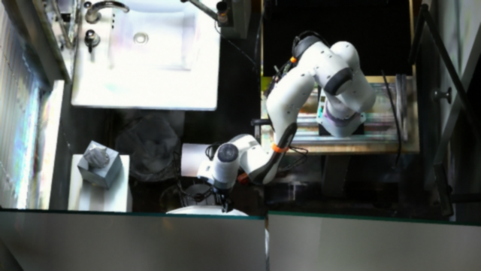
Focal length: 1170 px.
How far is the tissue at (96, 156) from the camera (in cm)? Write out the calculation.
Real size ≈ 8.5 cm
Opposite edges: (91, 166), (102, 146)
Apparent size = √((102 − 91)² + (166 − 146)²) = 23 px
Distance = focal length × real size ÷ apparent size = 1170 × 8.5 ÷ 23 = 432.4 cm
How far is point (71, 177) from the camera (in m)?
4.359
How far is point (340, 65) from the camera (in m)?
3.752
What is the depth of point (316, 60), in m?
3.756
